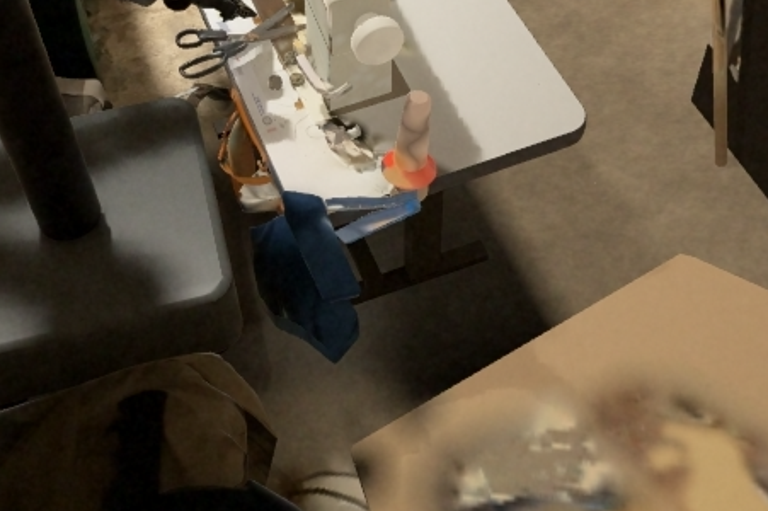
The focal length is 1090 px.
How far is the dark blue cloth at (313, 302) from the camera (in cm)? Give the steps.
Actual span ≈ 25.2 cm
Edge pixels: (277, 216), (338, 362)
Span in pixels = √((338 − 277)² + (362 − 216)²) = 158 px
Depth = focal length × actual span / span in pixels = 1090 × 25.2 / 158 = 173.8 cm
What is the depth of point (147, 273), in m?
2.170
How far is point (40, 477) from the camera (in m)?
1.797
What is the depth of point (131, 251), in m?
2.204
